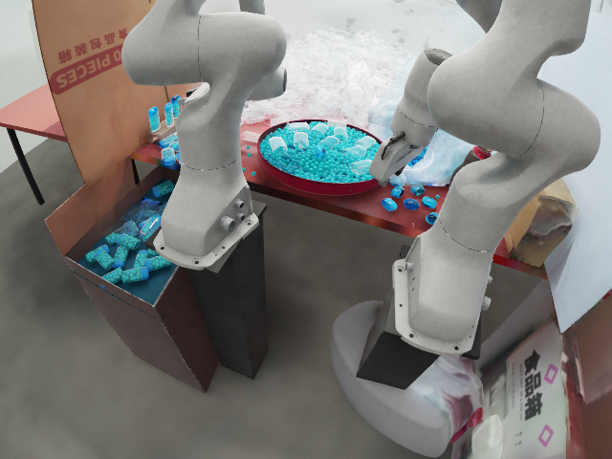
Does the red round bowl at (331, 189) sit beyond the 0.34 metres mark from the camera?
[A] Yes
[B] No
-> A
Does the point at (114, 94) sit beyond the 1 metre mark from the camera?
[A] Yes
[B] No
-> B
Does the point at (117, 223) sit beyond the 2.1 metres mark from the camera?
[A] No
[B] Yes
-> A
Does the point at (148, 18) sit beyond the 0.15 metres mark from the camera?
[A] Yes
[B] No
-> A
